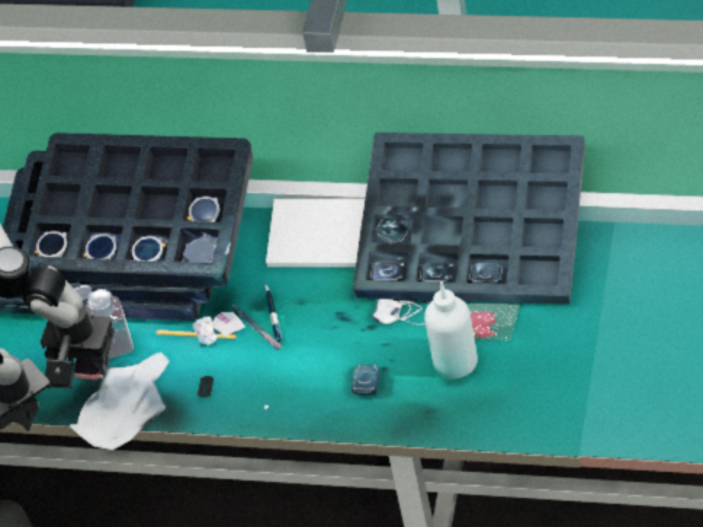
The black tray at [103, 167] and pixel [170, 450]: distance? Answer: 0.88 m
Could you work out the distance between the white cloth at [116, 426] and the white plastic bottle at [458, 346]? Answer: 0.56 m
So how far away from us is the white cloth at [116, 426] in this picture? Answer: 4.33 m
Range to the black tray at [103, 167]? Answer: 4.54 m
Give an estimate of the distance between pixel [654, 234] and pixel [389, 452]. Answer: 0.59 m
